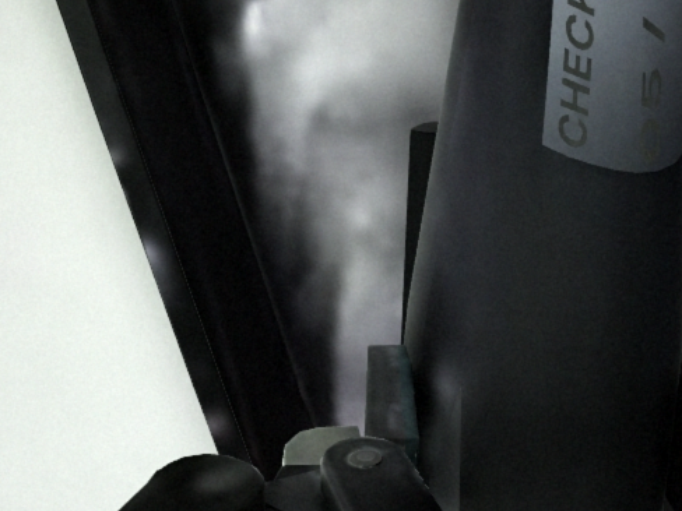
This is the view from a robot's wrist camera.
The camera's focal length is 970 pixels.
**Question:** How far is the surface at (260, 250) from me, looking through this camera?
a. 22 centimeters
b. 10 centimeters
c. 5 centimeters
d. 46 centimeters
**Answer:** a. 22 centimeters

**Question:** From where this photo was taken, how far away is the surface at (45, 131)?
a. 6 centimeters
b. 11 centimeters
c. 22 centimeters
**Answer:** c. 22 centimeters

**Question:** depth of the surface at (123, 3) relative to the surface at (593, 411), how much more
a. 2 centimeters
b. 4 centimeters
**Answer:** b. 4 centimeters

